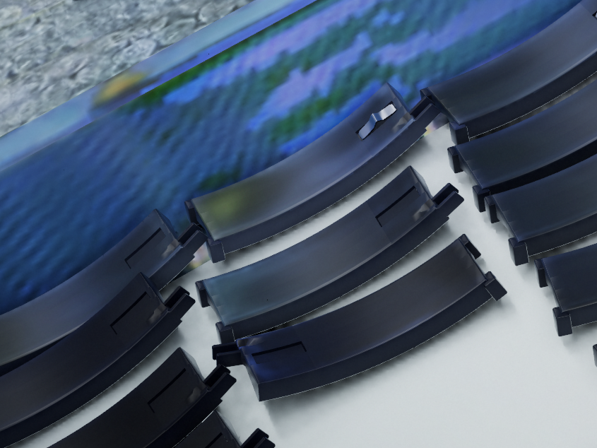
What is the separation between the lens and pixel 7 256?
2.450ft

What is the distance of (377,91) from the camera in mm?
748

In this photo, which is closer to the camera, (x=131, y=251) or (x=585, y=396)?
(x=585, y=396)

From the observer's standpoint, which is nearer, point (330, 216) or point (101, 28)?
point (330, 216)

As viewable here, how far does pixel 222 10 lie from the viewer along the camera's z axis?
836mm

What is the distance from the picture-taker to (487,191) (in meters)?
0.705

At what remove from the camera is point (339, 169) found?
73.6 cm

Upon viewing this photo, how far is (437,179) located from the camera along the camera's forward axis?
28.72 inches

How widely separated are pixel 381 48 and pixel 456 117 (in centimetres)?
2.9

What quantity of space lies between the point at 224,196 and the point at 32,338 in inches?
2.04

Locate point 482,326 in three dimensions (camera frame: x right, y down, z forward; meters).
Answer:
(0.036, 0.020, 0.683)

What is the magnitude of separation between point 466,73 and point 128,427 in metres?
0.113

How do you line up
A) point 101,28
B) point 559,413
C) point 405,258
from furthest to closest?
point 101,28 → point 405,258 → point 559,413

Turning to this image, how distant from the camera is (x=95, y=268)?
745 millimetres

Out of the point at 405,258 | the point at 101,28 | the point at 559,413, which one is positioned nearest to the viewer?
the point at 559,413

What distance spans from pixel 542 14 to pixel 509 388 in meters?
0.121

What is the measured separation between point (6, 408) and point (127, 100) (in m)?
0.073

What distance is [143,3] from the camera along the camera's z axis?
855 millimetres

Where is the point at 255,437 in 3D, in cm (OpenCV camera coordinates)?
(-0.8, 4.1, 66.7)

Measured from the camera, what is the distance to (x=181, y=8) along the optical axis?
2.773 feet

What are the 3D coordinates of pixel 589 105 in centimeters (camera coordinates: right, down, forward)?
(6.0, -2.5, 71.7)

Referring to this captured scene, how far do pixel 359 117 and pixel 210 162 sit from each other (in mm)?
34

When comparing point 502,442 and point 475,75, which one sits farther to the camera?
point 475,75
